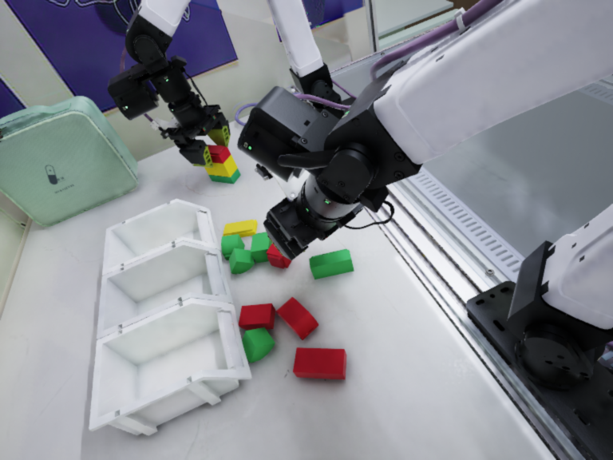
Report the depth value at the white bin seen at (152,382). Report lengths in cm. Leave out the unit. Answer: 51.3
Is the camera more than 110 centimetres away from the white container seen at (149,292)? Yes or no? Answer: No
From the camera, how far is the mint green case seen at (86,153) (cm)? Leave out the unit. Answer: 78.3
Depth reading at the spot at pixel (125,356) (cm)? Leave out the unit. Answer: 51.3
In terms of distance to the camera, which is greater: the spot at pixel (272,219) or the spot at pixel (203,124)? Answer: spot at pixel (203,124)
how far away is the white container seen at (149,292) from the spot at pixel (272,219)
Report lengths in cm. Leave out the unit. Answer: 32.1
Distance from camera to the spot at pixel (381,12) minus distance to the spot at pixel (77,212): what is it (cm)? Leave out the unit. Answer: 41.1
